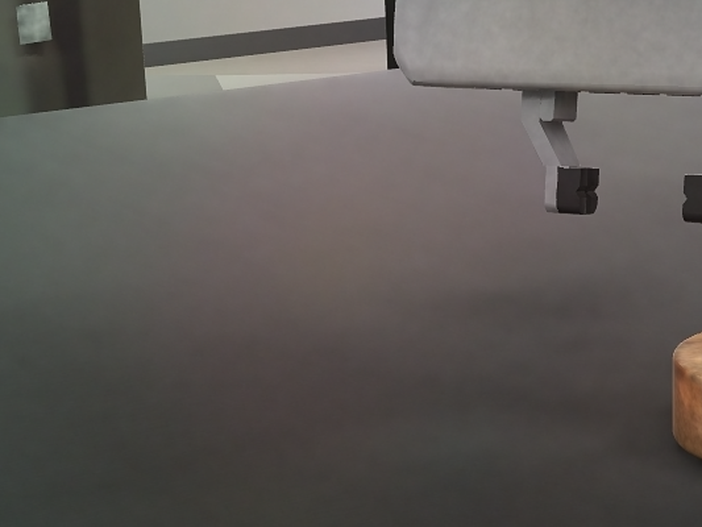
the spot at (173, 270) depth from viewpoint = 905 mm
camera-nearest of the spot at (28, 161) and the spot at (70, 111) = The spot at (28, 161)
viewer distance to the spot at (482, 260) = 898 mm
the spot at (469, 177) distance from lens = 1086 mm
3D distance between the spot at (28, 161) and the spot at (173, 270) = 323 mm
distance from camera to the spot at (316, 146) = 1198 mm
